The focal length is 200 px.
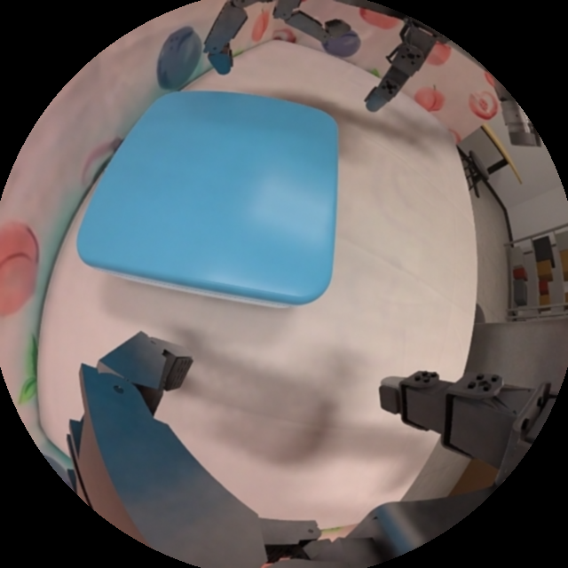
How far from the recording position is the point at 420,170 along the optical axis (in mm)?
260

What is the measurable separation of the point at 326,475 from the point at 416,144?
0.562 meters

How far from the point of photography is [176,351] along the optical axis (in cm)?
9.4

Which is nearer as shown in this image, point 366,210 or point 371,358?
point 371,358

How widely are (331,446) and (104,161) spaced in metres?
0.429

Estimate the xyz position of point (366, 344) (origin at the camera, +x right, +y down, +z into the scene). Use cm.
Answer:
(8.6, 6.3, 19.4)

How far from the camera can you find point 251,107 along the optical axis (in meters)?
0.128

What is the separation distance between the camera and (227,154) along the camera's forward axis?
0.385 ft

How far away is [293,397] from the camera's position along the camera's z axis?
17.1 centimetres

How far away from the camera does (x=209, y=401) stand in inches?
6.12

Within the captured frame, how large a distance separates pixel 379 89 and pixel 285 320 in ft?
0.762

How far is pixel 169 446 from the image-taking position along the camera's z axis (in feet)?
0.089

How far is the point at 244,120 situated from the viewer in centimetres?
12.5

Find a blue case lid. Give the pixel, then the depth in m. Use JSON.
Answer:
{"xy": [224, 206], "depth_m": 0.112}

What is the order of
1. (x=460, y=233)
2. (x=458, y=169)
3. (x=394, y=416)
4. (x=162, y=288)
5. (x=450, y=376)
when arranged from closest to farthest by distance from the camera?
(x=162, y=288)
(x=394, y=416)
(x=450, y=376)
(x=460, y=233)
(x=458, y=169)

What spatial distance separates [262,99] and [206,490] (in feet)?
0.766

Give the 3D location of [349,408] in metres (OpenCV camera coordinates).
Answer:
(0.069, 0.132, 0.181)

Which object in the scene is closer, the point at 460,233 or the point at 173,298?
the point at 173,298
